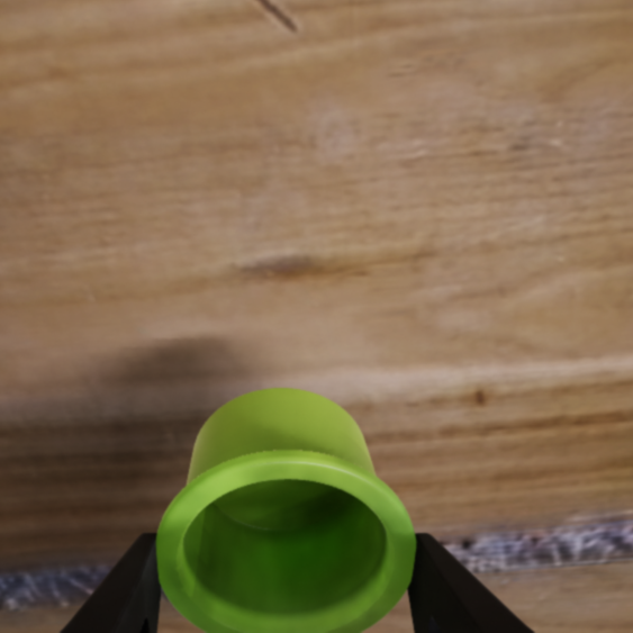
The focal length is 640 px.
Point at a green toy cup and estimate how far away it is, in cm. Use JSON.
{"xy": [250, 531], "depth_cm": 15.3}
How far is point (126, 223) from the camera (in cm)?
18.4
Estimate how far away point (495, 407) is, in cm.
21.3
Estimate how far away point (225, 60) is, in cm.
16.5
